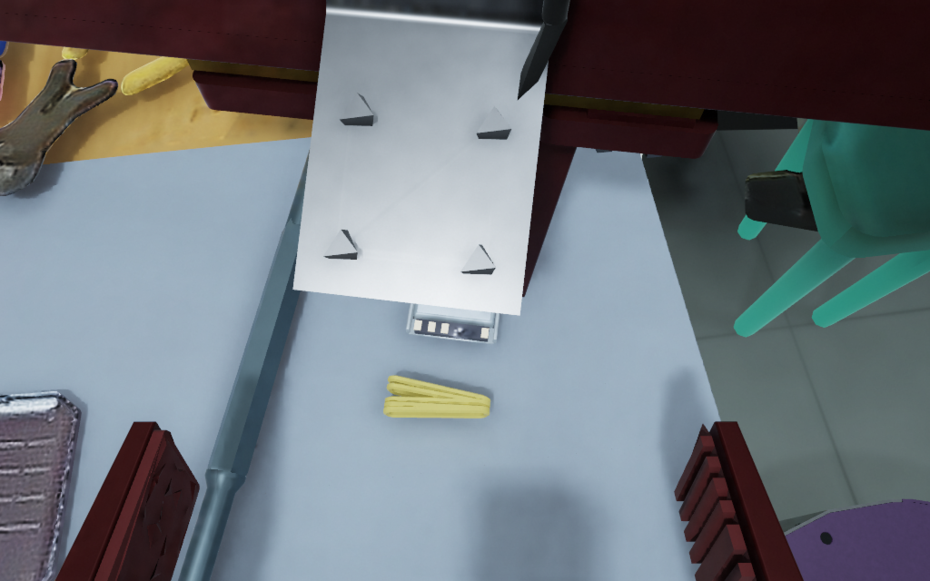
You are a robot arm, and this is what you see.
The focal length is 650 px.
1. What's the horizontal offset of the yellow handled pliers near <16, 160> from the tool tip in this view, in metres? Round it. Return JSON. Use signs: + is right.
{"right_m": -0.12}
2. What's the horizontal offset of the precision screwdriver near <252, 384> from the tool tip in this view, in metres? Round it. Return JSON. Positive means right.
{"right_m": -0.05}
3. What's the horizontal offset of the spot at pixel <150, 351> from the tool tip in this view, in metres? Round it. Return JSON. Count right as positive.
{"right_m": -0.08}
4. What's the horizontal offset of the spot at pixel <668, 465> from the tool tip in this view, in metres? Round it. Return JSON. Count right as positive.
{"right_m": 0.05}
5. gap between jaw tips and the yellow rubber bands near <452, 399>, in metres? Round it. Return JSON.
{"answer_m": 0.04}
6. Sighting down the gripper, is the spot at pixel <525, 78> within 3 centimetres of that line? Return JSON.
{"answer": false}
